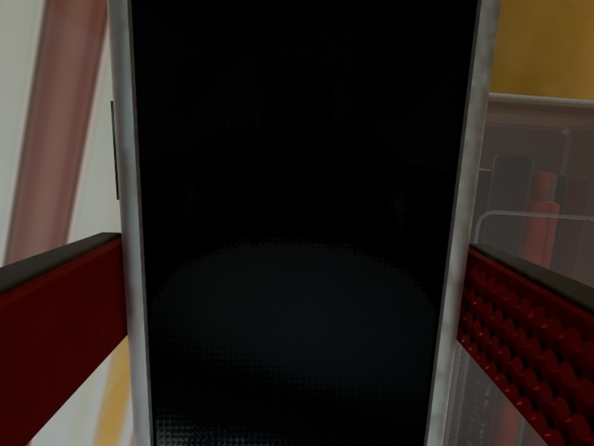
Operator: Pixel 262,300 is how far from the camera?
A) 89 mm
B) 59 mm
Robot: A)
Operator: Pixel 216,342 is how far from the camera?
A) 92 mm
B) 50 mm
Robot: A)
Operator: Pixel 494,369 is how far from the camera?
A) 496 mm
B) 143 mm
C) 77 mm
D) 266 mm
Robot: C)
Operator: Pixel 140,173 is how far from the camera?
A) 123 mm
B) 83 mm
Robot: B)
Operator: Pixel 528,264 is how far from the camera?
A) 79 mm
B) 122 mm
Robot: A)
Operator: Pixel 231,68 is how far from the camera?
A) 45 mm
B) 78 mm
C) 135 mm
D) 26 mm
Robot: B)
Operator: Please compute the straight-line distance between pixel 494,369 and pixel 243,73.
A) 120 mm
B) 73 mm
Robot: B)
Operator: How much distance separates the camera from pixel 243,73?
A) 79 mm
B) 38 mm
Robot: A)
